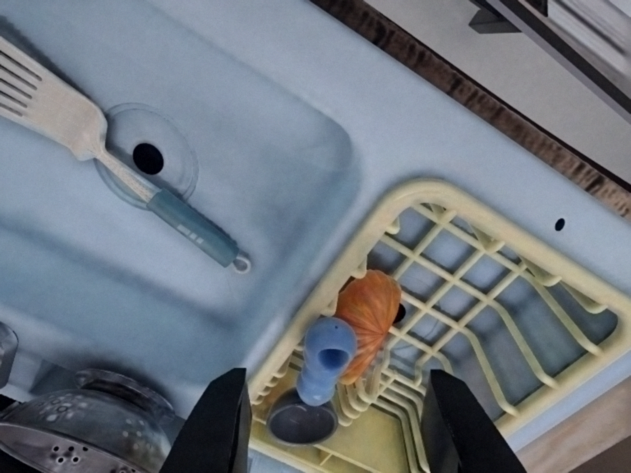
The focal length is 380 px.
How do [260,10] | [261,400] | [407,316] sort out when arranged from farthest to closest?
1. [407,316]
2. [261,400]
3. [260,10]

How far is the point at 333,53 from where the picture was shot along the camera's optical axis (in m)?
0.13

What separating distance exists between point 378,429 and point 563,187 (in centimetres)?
18.5

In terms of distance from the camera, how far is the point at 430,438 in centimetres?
11.1

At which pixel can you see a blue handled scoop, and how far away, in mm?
(301, 415), 216 mm

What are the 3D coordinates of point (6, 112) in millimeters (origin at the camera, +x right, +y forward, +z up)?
(-161, 198, 64)

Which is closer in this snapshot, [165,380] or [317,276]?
[317,276]

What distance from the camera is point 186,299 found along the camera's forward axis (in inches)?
10.25

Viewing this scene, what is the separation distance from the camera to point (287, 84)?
0.14 meters

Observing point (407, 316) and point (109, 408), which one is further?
point (407, 316)

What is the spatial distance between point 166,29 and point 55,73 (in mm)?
67

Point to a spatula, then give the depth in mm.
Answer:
(55, 103), 199 mm

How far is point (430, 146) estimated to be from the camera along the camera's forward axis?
0.461 feet

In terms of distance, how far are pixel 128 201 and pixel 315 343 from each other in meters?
0.15

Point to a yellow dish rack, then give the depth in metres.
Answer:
(360,433), 0.237 metres

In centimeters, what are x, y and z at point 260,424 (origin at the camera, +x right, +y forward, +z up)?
(-3.3, 22.3, -11.0)

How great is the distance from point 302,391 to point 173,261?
0.408 ft

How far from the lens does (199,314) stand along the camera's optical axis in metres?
0.26

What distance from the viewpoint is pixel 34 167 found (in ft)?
0.74

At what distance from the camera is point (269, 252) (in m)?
0.23
